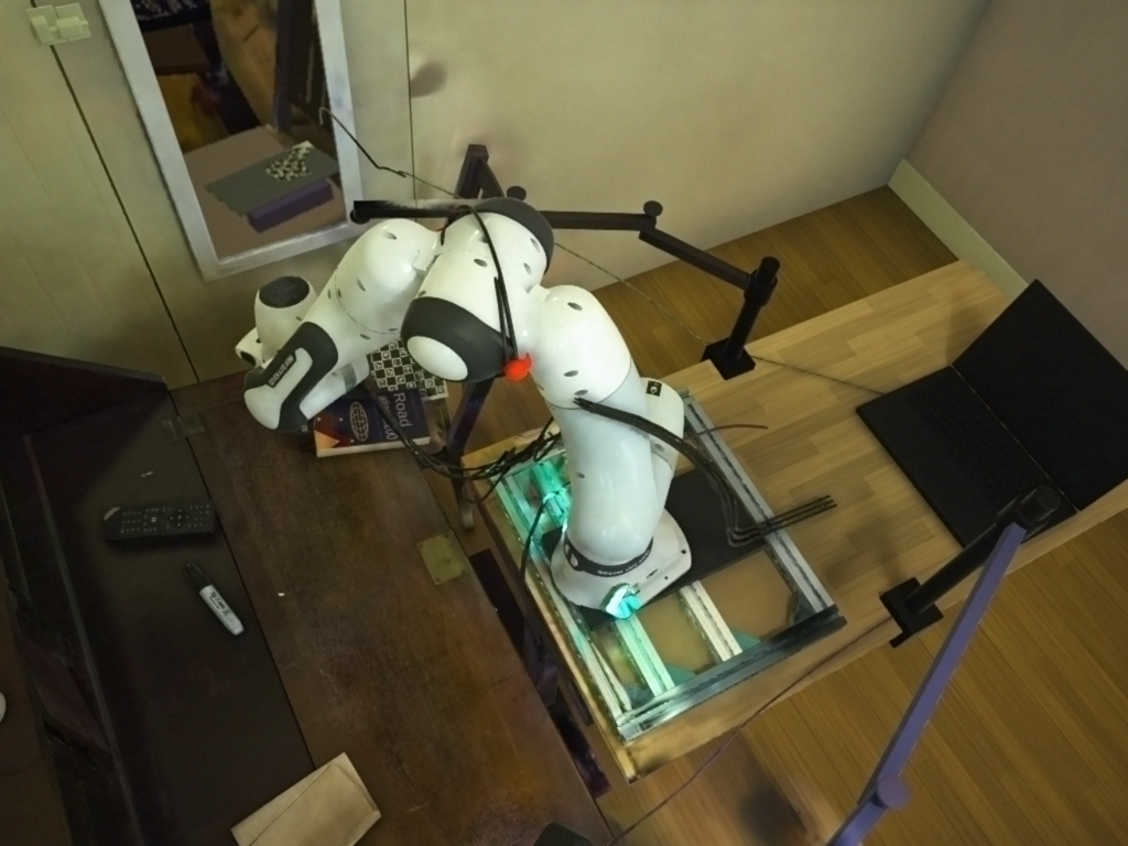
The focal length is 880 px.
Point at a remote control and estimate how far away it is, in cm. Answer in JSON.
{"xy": [158, 522], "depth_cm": 133.7}
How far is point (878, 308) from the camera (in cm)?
183.5
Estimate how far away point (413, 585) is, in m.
1.39
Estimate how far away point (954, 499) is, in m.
1.58
